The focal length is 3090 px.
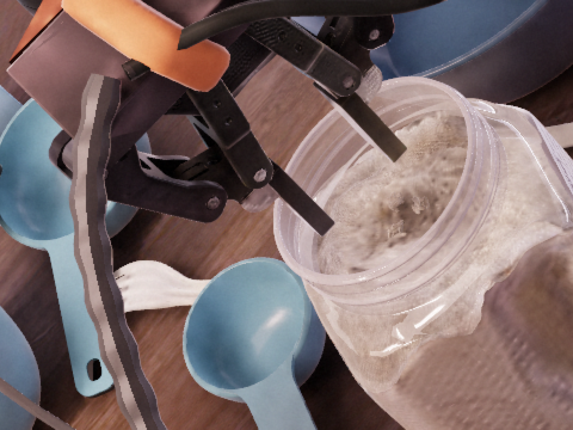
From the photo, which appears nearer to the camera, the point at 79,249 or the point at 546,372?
the point at 79,249

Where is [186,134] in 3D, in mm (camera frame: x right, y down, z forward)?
(-46, -37, 1420)

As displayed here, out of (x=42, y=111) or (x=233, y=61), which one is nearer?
(x=233, y=61)

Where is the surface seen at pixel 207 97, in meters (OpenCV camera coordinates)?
(-0.026, -0.039, 1.029)

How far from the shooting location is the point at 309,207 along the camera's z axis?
3.547 feet

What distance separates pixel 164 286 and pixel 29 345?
66mm

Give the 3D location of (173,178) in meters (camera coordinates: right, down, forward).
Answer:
(-0.039, -0.013, 1.067)

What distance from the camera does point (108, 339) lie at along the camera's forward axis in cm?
89.3

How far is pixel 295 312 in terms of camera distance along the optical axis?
130.2cm

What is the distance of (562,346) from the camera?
1118 mm

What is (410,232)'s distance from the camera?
113.1 centimetres

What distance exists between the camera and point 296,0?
90.8cm

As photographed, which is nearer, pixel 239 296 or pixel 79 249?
pixel 79 249

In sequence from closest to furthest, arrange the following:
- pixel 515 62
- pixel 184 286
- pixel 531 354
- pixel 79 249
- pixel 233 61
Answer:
1. pixel 79 249
2. pixel 233 61
3. pixel 531 354
4. pixel 515 62
5. pixel 184 286

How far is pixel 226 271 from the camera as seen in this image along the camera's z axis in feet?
4.242

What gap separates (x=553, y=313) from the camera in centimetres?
111.0

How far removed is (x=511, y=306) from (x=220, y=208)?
0.114 m

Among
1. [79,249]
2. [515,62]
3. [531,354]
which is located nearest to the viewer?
[79,249]

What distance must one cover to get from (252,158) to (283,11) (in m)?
0.154

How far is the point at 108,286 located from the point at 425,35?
1.603 feet

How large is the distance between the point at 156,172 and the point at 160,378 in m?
0.308

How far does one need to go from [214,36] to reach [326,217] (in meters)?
0.181

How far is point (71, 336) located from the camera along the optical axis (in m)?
1.367
